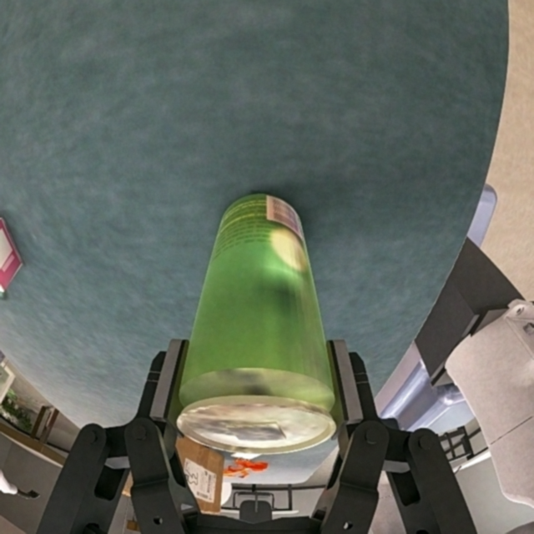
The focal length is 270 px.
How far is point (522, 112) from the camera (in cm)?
65.4
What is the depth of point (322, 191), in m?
0.18
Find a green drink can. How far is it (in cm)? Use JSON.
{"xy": [258, 350], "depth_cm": 8.0}
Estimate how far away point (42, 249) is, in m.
0.20
